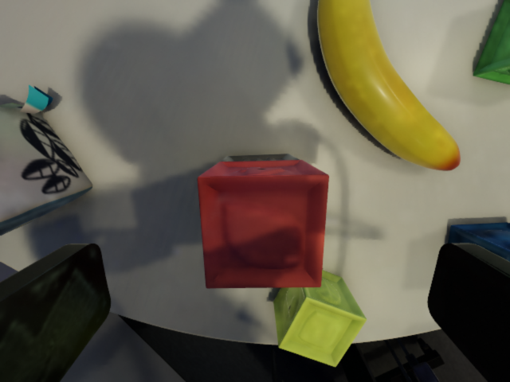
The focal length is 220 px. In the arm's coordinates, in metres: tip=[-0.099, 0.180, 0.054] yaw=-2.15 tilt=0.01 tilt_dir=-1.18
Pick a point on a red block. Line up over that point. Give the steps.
Red block: pixel (268, 221)
Where the gripper would land: (264, 221)
Offset right in the picture ≈ 0.001 m
Offset up in the picture ≈ 0.000 m
Picture right, in the arm's axes = (cos(yaw), sin(yaw)) = (cos(-2.15), sin(-2.15)) = (-0.547, -0.837)
Picture up, in the arm's axes = (-sin(yaw), cos(yaw)) = (0.837, -0.547)
Move = offset right · picture right + offset up · picture up = 0.001 · (-0.547, -0.837) + 0.000 · (0.837, -0.547) = (-0.001, -0.001) m
Target = tip + move = (-0.099, 0.180) + (-0.001, -0.001) = (-0.100, 0.179) m
Distance to move = √((-0.001)² + (-0.001)²) = 0.001 m
Lined up already (within 0.02 m)? 0.001 < 0.02, so yes
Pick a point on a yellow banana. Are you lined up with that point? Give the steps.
Yellow banana: pixel (346, 27)
Where the gripper would land: (264, 221)
Offset right in the picture ≈ 0.053 m
Offset up in the picture ≈ 0.102 m
Picture right, in the arm's axes = (cos(yaw), sin(yaw)) = (cos(-2.15), sin(-2.15)) = (-0.547, -0.837)
Picture up, in the arm's axes = (-sin(yaw), cos(yaw)) = (0.837, -0.547)
Move = offset right · picture right + offset up · picture up = 0.053 · (-0.547, -0.837) + 0.102 · (0.837, -0.547) = (0.056, -0.100) m
Target = tip + move = (-0.099, 0.180) + (0.056, -0.100) = (-0.043, 0.080) m
Distance to move = √(0.056² + (-0.100)²) = 0.115 m
Lined up (within 0.02 m)? 0.115 ≥ 0.02, so no
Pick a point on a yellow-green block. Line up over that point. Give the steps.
Yellow-green block: pixel (325, 309)
Where the gripper would land: (264, 221)
Offset right in the picture ≈ 0.052 m
Offset up in the picture ≈ -0.099 m
Picture right, in the arm's axes = (cos(yaw), sin(yaw)) = (cos(-2.15), sin(-2.15)) = (-0.547, -0.837)
Picture up, in the arm's axes = (-sin(yaw), cos(yaw)) = (0.837, -0.547)
Move = offset right · picture right + offset up · picture up = 0.052 · (-0.547, -0.837) + (-0.099) · (0.837, -0.547) = (-0.111, 0.011) m
Target = tip + move = (-0.099, 0.180) + (-0.111, 0.011) = (-0.210, 0.191) m
Distance to move = √((-0.111)² + 0.011²) = 0.112 m
Lined up already (within 0.02 m)? 0.112 ≥ 0.02, so no
